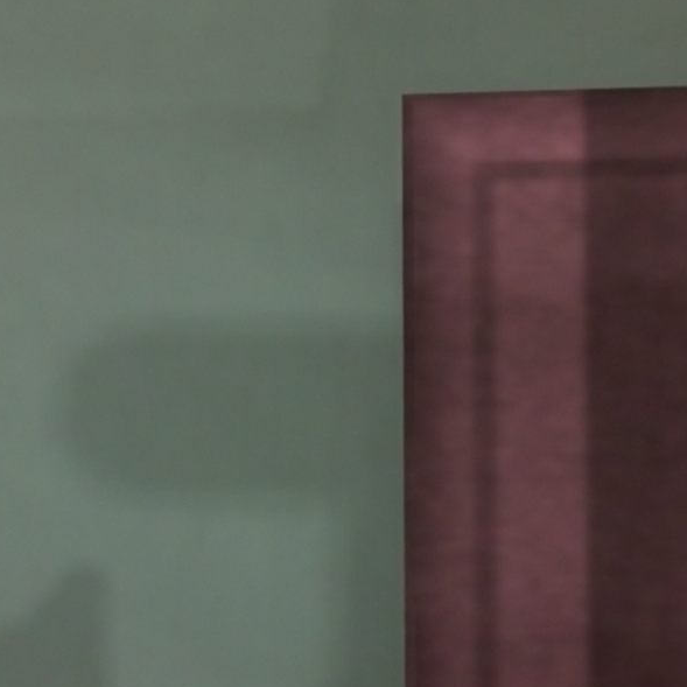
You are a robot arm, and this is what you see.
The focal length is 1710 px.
Input: When you look at this photo, can you tell me which of the two, point column 630, row 377 or point column 98, row 202, is positioned farther away from the camera that took it?
Output: point column 98, row 202
Input: Between point column 98, row 202 and point column 535, row 37, how far is it? Measure in cm.
Output: 7.3 cm
Input: Okay, point column 538, row 133 versus point column 535, row 37: which one's closer to the camera?
Output: point column 538, row 133
Input: Range to point column 55, row 221? Measure in cm.
Output: 27.6 cm
